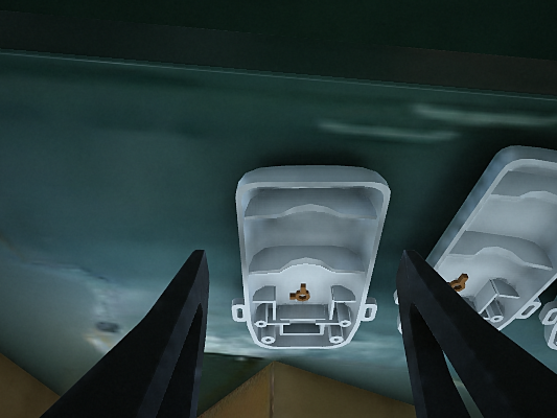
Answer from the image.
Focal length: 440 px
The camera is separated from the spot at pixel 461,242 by 14.5 cm.
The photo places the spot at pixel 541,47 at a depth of 86.7 cm.
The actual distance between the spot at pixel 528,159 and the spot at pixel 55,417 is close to 11.9 cm.
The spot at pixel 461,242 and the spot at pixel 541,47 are 91.5 cm apart.
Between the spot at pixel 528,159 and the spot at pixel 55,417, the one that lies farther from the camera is the spot at pixel 528,159.
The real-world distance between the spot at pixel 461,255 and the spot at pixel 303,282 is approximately 5.7 cm.
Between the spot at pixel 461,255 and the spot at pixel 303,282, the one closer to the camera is the spot at pixel 461,255.
